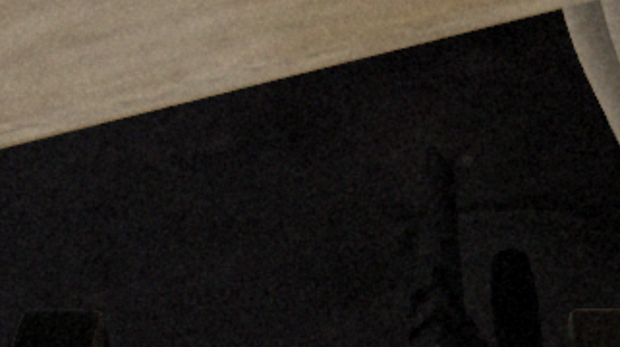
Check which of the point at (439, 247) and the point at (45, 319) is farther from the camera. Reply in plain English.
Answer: The point at (439, 247), it's more distant.
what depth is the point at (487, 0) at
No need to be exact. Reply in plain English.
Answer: The camera is 13in from the point at (487, 0).
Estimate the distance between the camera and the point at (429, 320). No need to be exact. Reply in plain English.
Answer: It's roughly 18in from the lens.
